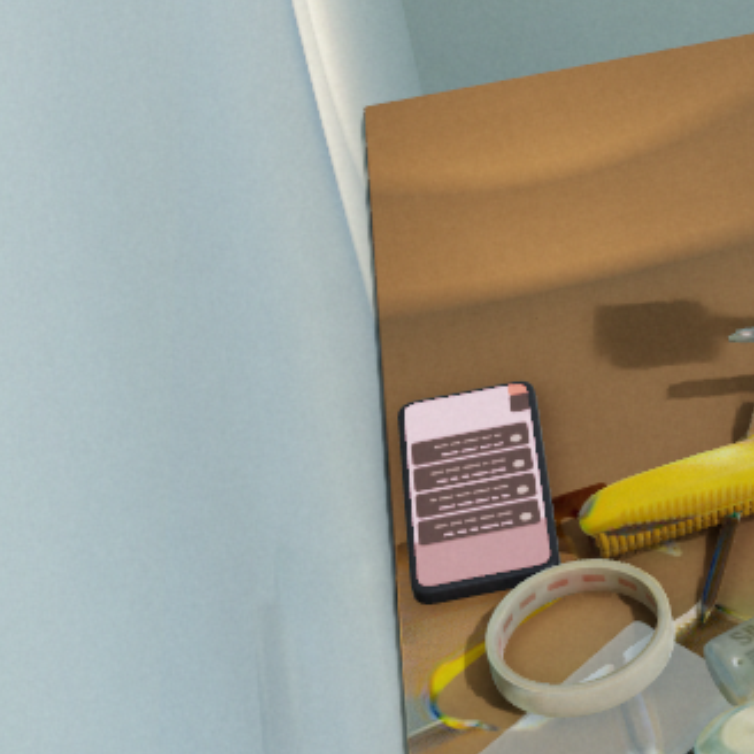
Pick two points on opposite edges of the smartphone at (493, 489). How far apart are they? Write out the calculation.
Actual span ≈ 7.0 cm
Endpoints: (404, 503), (549, 482)
Span in the image = √((549 - 404)² + (503 - 482)²) = 147 px
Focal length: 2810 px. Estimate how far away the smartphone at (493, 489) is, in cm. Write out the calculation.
Distance from the camera = focal length × actual span / span in the image = 2810 × 7.0 / 147 = 133.8 cm
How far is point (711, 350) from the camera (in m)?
1.426
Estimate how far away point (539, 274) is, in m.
1.504
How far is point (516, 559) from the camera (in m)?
1.299
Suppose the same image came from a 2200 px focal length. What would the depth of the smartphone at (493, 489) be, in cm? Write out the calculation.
Distance from the camera = focal length × actual span / span in the image = 2200 × 7.0 / 147 = 104.8 cm
